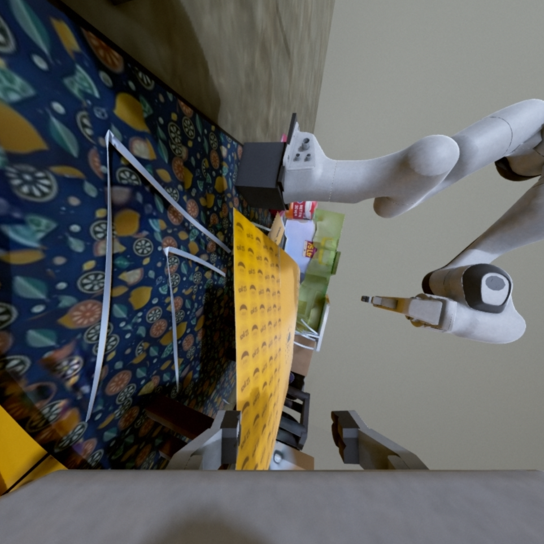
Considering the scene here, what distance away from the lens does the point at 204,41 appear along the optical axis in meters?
0.337

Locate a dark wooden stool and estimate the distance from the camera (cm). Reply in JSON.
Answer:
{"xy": [161, 403], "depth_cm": 34.4}

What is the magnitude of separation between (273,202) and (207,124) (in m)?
0.272

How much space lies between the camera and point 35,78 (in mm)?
151

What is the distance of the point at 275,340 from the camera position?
318 mm

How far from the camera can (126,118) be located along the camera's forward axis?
224mm

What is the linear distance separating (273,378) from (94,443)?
30.4 cm

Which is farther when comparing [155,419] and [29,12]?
[155,419]

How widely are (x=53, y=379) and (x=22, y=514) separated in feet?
0.848

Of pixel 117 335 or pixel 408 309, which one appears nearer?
pixel 117 335

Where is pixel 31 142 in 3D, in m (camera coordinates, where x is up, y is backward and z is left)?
(0.119, -0.154, 0.225)

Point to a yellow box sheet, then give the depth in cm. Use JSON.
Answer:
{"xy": [257, 340], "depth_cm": 24.8}

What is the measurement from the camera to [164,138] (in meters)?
0.281

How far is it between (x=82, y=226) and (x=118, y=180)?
0.254ft

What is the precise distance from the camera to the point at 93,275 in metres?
0.216

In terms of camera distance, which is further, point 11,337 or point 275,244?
point 275,244

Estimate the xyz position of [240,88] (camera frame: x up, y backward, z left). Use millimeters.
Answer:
(497, -481, 91)

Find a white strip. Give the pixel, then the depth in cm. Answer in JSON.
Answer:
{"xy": [107, 277], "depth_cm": 22.7}

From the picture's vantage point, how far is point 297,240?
1.307 m

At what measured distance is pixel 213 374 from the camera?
2.028ft
